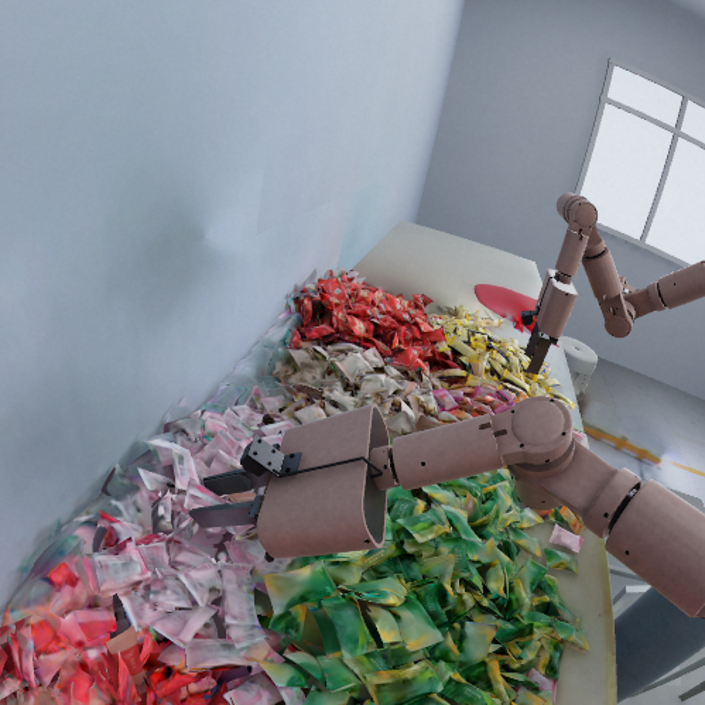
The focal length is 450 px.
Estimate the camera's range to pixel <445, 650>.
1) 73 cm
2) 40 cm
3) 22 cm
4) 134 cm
2

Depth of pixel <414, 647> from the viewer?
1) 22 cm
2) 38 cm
2

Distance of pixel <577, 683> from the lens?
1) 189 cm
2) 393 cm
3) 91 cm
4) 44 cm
4

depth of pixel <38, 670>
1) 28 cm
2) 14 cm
1

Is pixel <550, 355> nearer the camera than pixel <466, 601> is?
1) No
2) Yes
1

